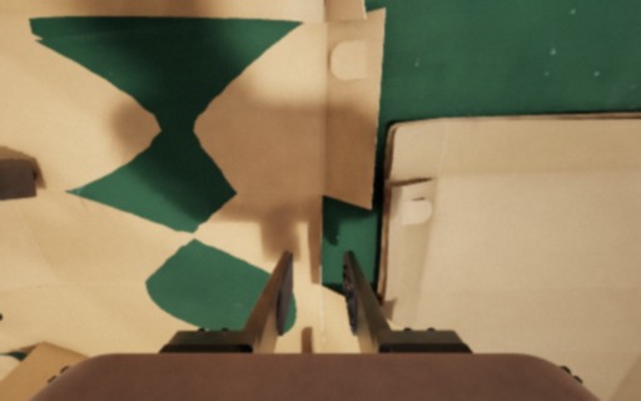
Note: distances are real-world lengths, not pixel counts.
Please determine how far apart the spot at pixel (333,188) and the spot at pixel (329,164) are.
1.7 cm.
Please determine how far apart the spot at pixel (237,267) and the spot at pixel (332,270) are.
8.4 cm.
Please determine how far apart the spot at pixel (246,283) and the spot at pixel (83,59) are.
19.5 cm.
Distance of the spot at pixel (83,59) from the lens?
15.4 cm.
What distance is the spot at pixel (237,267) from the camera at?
22.0 cm.
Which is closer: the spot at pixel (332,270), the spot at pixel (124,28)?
The spot at pixel (124,28).
